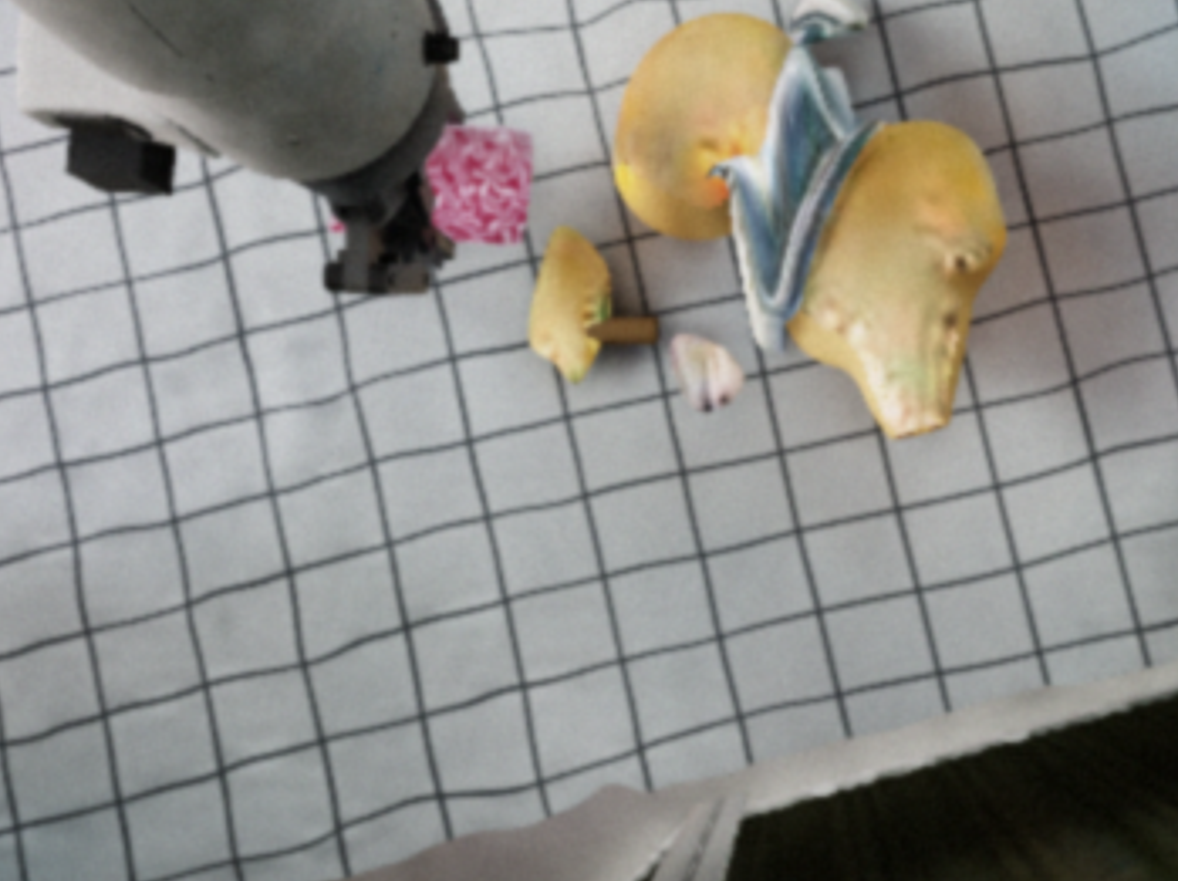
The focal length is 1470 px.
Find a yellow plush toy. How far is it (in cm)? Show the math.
Pixel: (896, 217)
Edge pixels: (672, 30), (965, 339)
Span in the image = √((965 − 672)² + (339 − 30)²) = 426 px
Physical span ≈ 18.5 cm
Depth = focal length × physical span ÷ span in the image = 1470 × 18.5 ÷ 426 = 63.8 cm
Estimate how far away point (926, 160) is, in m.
0.631
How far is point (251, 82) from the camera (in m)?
0.400
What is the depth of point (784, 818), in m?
1.147
